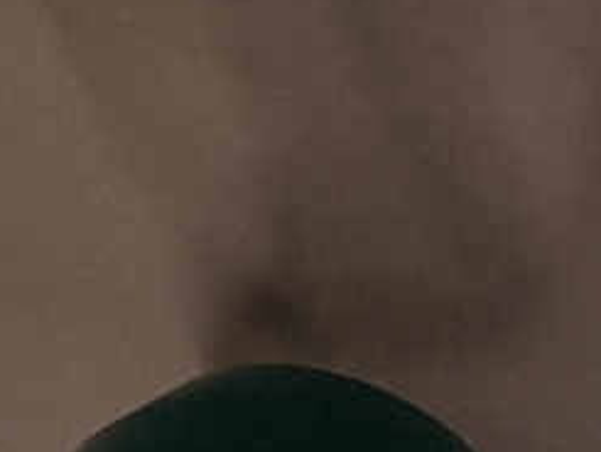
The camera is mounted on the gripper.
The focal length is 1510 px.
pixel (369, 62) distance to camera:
6 inches
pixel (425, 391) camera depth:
8 inches
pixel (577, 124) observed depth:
6 inches
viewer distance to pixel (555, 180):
6 inches
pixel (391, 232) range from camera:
7 inches
